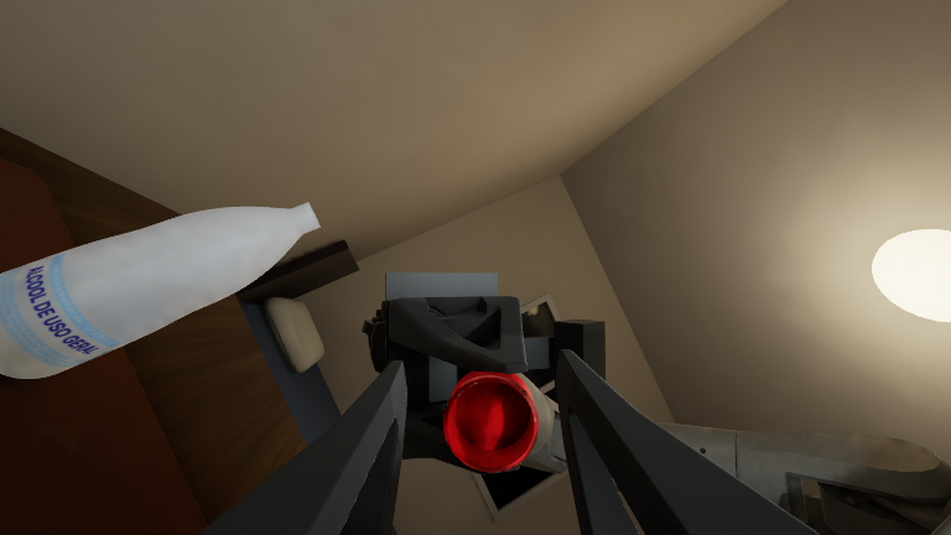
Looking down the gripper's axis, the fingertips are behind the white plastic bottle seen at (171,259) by 18.2cm.
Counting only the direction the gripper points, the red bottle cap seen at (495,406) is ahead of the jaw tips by 1.4cm.
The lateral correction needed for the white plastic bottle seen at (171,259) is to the left.
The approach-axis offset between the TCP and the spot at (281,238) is 22.5cm.
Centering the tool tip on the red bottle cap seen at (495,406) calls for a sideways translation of 0.6cm to the right.
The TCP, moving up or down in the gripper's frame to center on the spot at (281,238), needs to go 7.1cm down.
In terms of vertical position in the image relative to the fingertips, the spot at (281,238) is further up.
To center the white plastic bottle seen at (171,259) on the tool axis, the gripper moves 22.9cm to the left and 6.6cm down.
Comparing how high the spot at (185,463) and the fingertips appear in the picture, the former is lower.
